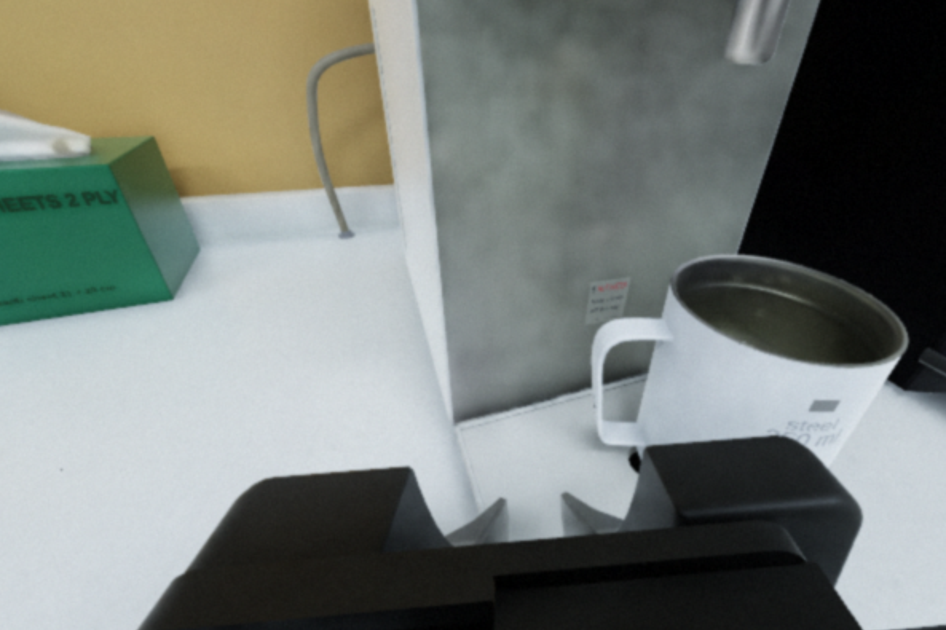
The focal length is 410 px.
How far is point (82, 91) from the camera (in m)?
0.374
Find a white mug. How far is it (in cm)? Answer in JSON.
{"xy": [763, 361], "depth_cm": 13.5}
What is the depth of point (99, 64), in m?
0.370
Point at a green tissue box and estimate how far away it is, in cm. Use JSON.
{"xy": [2, 219], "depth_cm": 28.9}
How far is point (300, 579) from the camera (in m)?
0.036
